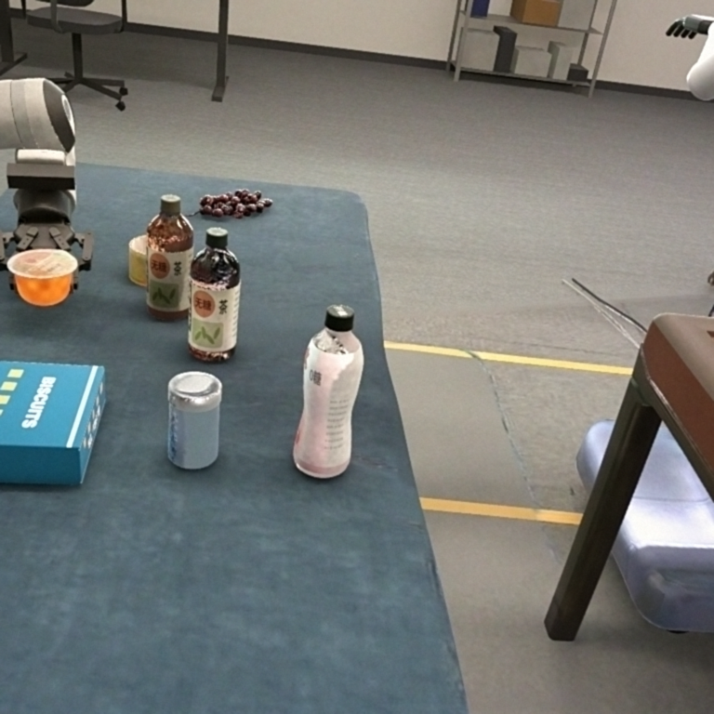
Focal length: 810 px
Tell me which of the pink drink bottle at pixel [332, 391] and the orange cup at pixel [33, 268] sits nearer to the lens. Answer: The pink drink bottle
What's the 3D distance the pink drink bottle at pixel [332, 391] to the orange cup at pixel [33, 268]? Answer: Around 0.50 metres
Which object lies further away from the lens, the cylindrical container at pixel [195, 442] or the reddish brown bottle at pixel [165, 229]? Answer: The reddish brown bottle
